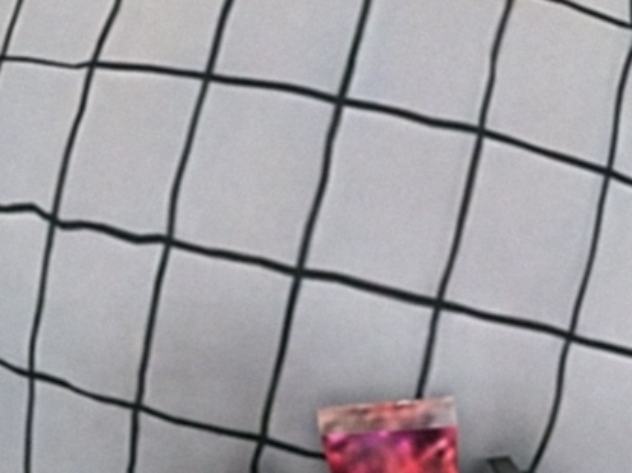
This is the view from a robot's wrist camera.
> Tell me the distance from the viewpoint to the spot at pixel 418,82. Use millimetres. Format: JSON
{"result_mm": 146}
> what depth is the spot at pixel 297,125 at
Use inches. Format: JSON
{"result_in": 5.8}
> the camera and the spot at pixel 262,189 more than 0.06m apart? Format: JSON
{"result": true}
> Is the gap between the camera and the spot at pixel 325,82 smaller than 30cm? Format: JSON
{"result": true}
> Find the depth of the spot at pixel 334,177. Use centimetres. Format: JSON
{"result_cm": 14.6}
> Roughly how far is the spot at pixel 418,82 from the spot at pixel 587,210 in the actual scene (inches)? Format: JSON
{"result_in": 2.3}
